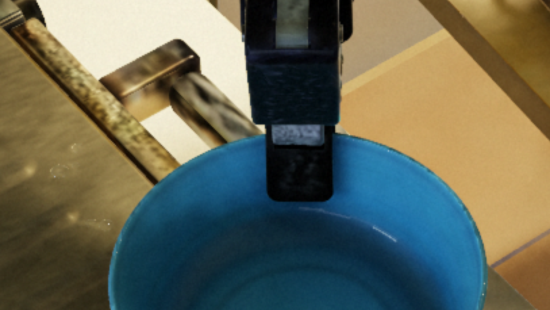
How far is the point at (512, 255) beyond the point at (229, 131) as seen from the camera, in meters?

around 1.472 m

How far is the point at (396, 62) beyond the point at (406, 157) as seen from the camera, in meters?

around 1.791 m

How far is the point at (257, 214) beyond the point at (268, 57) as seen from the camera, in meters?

around 0.101 m

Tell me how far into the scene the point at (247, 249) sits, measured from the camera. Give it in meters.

around 0.753 m

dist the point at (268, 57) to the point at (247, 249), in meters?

around 0.117 m

